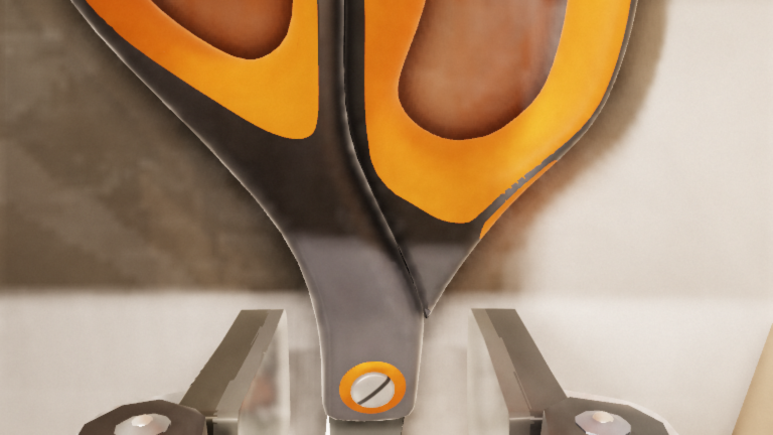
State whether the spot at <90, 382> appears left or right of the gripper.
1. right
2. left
2
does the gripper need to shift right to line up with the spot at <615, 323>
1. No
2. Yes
2
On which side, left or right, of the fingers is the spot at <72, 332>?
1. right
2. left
2
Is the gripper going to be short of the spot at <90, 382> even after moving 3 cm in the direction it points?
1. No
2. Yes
1
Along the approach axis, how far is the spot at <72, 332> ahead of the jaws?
1.4 cm
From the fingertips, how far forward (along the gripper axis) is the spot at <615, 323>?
1.3 cm
